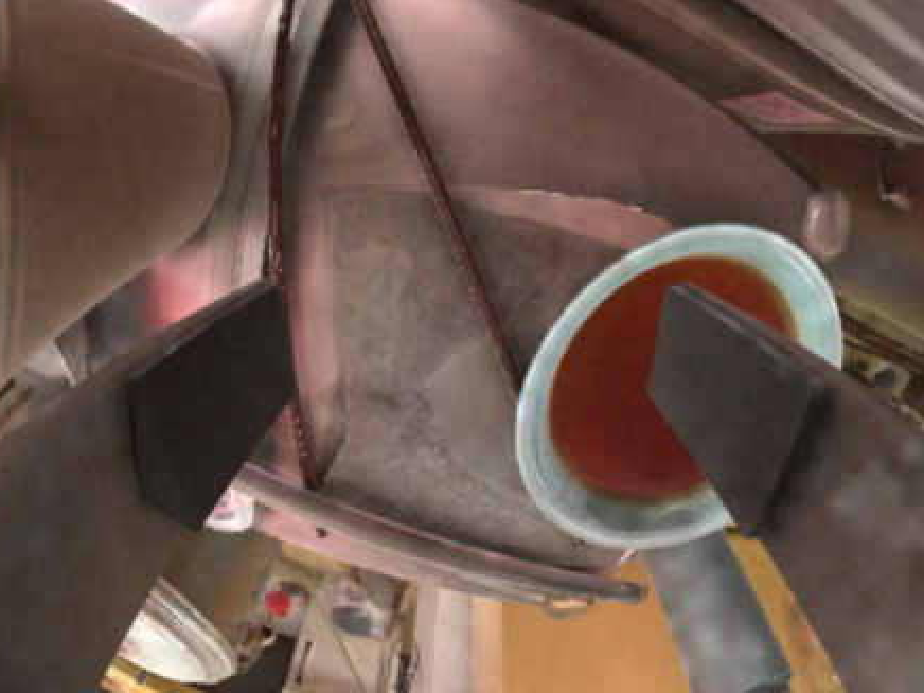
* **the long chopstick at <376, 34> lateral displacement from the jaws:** Left by 4.0 centimeters.
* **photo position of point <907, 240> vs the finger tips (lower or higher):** Higher.
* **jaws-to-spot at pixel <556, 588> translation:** Right by 5.6 centimeters, down by 23.1 centimeters, forward by 9.4 centimeters.
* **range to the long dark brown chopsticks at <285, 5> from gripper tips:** 16.5 centimeters.
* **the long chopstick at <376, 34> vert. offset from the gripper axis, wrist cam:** Up by 10.1 centimeters.
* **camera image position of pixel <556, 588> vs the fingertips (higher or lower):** Lower.
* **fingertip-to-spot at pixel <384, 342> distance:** 12.7 centimeters.
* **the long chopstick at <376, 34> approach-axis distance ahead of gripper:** 8.6 centimeters.
